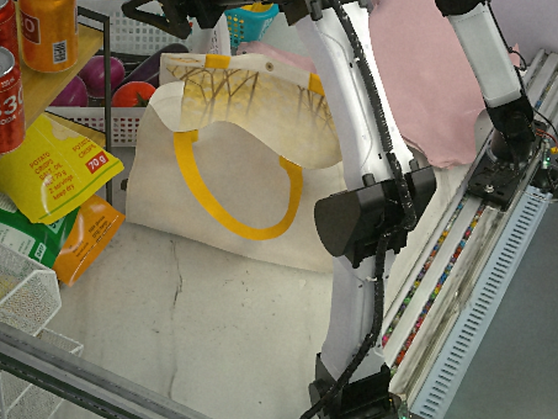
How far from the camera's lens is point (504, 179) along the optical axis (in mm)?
1894

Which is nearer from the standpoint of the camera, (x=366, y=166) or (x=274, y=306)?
(x=366, y=166)

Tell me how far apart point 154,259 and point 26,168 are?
29.3cm

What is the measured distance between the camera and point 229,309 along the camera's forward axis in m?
1.724

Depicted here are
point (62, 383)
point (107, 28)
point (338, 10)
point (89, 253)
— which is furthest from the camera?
point (89, 253)

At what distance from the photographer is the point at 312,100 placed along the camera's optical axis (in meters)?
1.754

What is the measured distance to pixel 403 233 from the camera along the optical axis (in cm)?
133.1

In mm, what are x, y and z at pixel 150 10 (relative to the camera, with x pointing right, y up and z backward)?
(-202, 315, -2005)

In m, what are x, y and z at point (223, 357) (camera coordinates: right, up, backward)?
(-0.073, -0.195, -1.668)

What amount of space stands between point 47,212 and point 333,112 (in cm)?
43.9

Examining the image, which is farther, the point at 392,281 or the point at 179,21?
the point at 392,281

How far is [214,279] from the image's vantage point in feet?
5.774

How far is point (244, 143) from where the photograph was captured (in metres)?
1.677

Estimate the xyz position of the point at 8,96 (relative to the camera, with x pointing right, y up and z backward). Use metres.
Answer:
(-0.285, 0.119, -1.343)

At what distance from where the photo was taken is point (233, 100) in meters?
1.815

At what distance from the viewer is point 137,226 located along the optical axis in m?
1.816

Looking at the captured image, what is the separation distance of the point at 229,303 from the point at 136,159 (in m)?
0.234

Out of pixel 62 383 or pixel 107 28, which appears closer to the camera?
pixel 62 383

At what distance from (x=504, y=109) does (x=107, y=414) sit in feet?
2.993

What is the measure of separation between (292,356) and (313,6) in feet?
1.944

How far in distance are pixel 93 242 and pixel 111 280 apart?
6.0cm

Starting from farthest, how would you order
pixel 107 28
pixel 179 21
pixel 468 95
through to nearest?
pixel 468 95
pixel 107 28
pixel 179 21

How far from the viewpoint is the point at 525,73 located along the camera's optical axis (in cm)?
213.0
